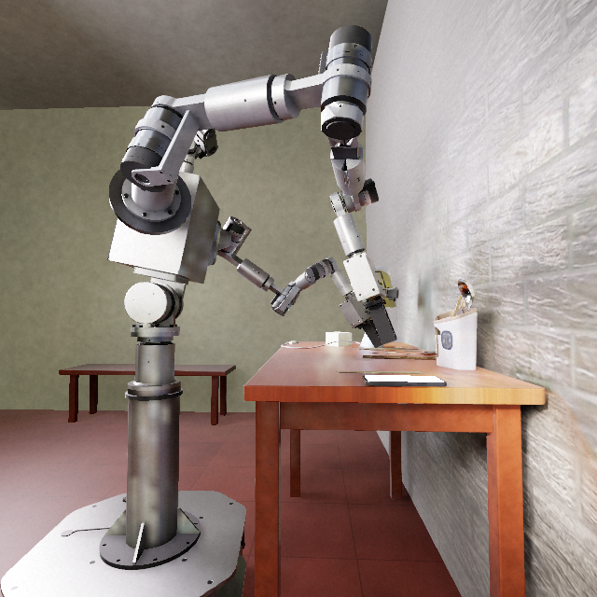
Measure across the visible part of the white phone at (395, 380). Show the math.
Real span ≈ 16.3 cm
Edge pixels: (363, 380), (446, 381)
Span in pixels = √((446 - 363)² + (381 - 380)²) = 83 px
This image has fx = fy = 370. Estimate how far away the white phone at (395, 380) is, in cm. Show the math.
Distance = focal length · real span / span in pixels = 370 · 16.3 / 83 = 72.7 cm
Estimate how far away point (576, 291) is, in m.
0.66
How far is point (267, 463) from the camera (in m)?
0.77
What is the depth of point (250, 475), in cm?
207.7
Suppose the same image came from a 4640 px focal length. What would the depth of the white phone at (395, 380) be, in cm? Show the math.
Distance = focal length · real span / span in pixels = 4640 · 16.3 / 83 = 911.2 cm
